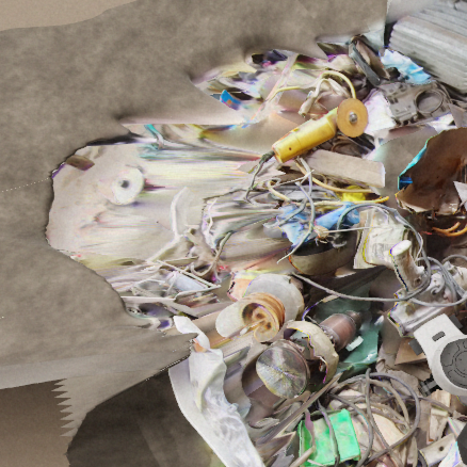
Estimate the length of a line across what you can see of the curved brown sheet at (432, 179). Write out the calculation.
Real size: about 20.1 cm
Edges: (420, 213), (450, 129)
Apparent size = sqrt((450 - 420)^2 + (213 - 129)^2) = 89 px
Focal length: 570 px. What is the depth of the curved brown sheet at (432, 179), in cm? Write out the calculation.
Distance from the camera = focal length * real size / apparent size = 570 * 20.1 / 89 = 128.7 cm
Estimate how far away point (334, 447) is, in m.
1.150
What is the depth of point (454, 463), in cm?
102.8
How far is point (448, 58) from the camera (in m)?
1.436
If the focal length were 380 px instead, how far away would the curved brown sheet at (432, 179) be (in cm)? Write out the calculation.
Distance from the camera = focal length * real size / apparent size = 380 * 20.1 / 89 = 85.8 cm
